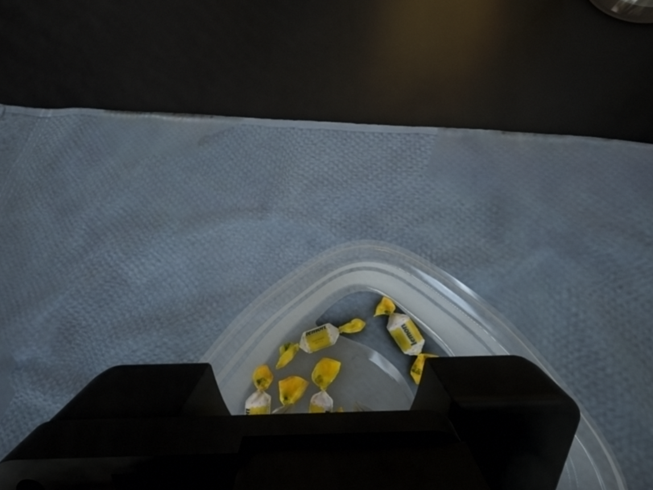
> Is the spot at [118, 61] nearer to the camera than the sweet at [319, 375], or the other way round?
The sweet at [319, 375] is nearer the lens.
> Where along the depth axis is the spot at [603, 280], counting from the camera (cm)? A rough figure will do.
Maybe 17 cm.
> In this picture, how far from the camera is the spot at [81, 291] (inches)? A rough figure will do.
It's 8 in away.
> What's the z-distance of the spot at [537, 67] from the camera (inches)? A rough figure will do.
Around 8 in.
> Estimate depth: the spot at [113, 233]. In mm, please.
It's 203 mm away.
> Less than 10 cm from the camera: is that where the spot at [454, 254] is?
no
